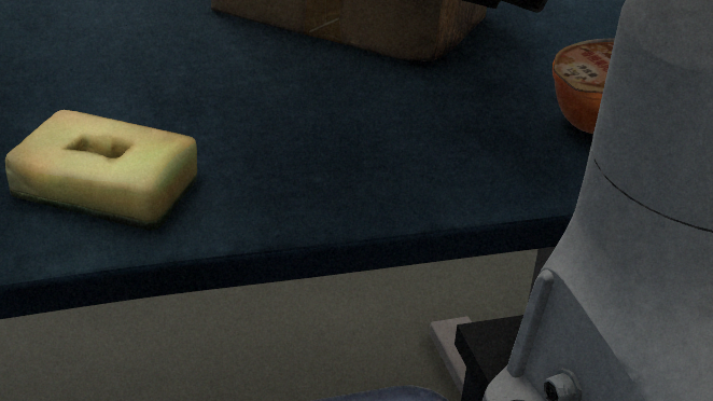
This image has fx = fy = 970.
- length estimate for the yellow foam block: 120 millimeters
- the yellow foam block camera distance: 638 millimeters
